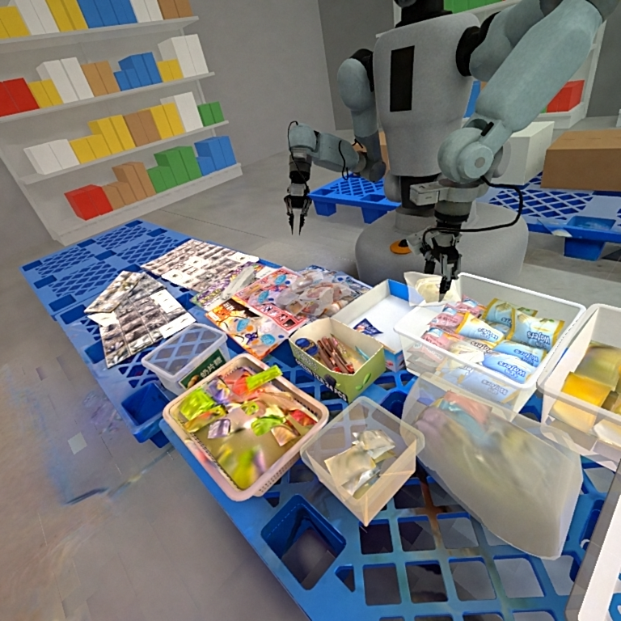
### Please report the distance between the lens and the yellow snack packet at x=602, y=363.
726 millimetres

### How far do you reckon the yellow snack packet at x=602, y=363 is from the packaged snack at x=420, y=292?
385 millimetres

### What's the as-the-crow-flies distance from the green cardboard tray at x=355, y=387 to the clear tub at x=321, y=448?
199 millimetres

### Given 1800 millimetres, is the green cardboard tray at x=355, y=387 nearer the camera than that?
yes

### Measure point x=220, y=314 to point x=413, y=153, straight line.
810 millimetres

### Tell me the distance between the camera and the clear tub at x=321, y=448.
695 millimetres

